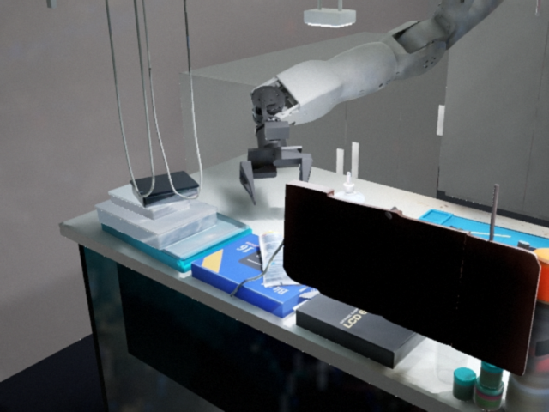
The small teal lidded jar at pixel x=485, y=404 lies at a distance from the spot at x=304, y=63 of about 78 cm.
From the viewpoint of this photo, the black box at pixel x=419, y=341 is 90 cm away.
Of the two, the small box at pixel x=125, y=192 and the small teal lidded jar at pixel x=485, y=404, the one nearest the camera is the small teal lidded jar.
